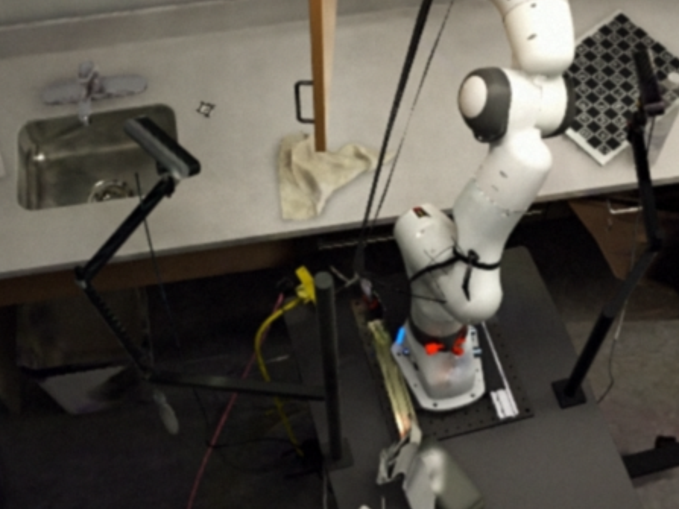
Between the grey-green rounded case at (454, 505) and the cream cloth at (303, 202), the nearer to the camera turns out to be the grey-green rounded case.
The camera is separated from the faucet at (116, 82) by 2.43 m.
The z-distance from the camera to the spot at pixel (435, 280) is 1.77 m.
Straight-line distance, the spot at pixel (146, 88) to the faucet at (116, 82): 0.07 m.
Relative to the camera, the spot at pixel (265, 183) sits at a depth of 2.30 m.
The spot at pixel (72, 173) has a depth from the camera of 2.49 m.
